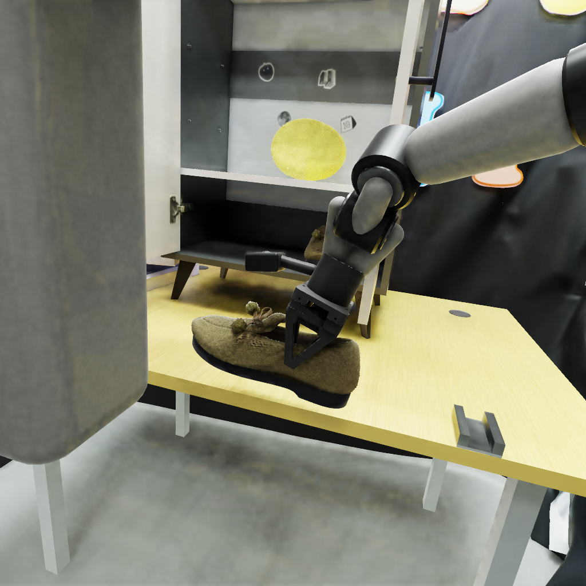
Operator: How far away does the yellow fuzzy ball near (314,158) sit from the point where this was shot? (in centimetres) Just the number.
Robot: 88
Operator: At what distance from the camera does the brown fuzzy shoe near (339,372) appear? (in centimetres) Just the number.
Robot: 46
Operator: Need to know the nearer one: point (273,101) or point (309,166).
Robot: point (309,166)
